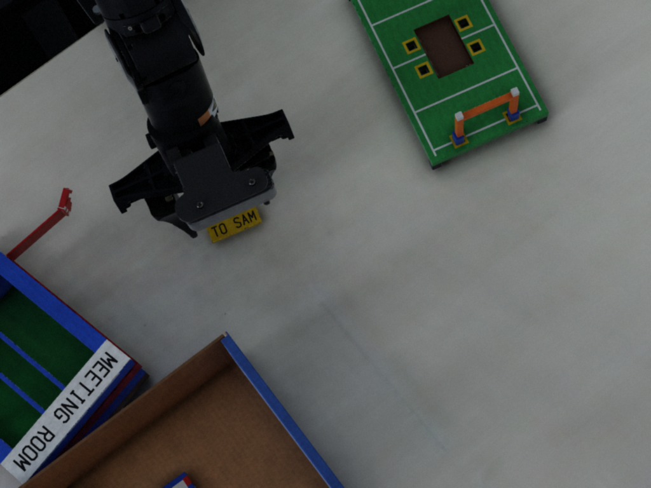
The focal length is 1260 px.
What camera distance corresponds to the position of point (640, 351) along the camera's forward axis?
1.105 m

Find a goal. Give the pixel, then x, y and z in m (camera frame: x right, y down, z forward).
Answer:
(512, 111), at (0.170, -0.121, 1.143)

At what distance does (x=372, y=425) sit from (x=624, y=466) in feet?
0.720

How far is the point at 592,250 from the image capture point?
1.137 meters

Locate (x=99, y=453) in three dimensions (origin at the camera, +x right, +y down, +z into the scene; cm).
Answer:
(-19.7, 18.3, 109.7)

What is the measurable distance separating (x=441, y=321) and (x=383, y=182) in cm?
14.4

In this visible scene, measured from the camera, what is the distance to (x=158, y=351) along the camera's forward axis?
3.764ft

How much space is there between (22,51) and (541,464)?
3.048 feet

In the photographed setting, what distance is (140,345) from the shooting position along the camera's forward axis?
45.30 inches

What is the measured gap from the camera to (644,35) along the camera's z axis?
3.921 feet

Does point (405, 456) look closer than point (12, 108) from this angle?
Yes

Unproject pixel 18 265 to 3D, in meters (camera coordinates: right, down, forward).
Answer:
(-0.275, 0.019, 1.127)

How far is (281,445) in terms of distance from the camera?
1107mm

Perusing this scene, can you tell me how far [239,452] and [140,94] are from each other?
33.1 centimetres

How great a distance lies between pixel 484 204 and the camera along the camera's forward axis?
116.0cm

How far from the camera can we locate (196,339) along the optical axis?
3.764 feet

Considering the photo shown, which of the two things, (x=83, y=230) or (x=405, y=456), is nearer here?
(x=405, y=456)

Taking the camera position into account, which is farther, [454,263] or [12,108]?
[12,108]
